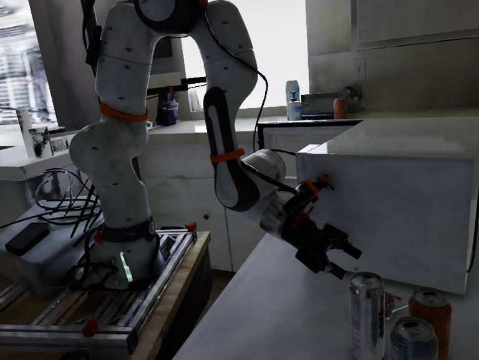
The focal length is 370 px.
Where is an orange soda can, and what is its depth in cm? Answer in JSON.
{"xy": [338, 107], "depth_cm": 189.3}
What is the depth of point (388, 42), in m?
1.80
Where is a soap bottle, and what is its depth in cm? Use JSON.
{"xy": [295, 107], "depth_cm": 198.8}
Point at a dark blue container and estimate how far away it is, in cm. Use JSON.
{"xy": [168, 119], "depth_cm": 248.2}
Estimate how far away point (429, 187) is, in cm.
75.8
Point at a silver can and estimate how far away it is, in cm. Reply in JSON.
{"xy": [369, 315], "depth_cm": 62.0}
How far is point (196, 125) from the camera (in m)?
2.38
